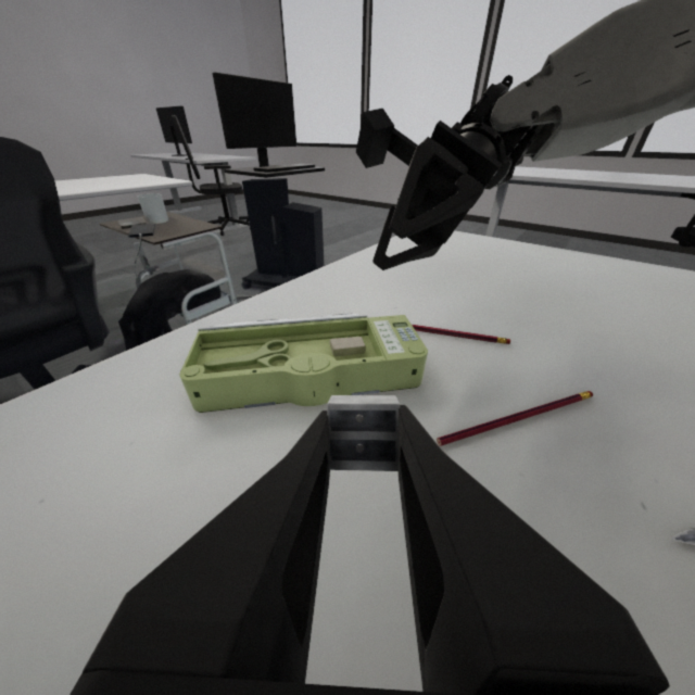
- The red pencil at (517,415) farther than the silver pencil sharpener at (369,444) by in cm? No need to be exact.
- It's 19 centimeters farther away.
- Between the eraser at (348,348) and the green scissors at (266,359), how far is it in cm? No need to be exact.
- It's about 9 centimeters.
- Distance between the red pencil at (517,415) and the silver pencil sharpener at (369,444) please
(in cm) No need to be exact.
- About 25 centimeters apart.
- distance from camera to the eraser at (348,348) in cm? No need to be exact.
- Somewhere near 34 centimeters.
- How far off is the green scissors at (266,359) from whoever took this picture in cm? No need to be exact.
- It's about 33 centimeters away.
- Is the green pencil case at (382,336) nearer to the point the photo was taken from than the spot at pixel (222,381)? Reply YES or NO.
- NO
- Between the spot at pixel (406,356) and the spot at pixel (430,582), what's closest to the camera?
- The spot at pixel (430,582) is nearer the lens.
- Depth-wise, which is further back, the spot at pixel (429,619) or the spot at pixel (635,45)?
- The spot at pixel (635,45) is more distant.
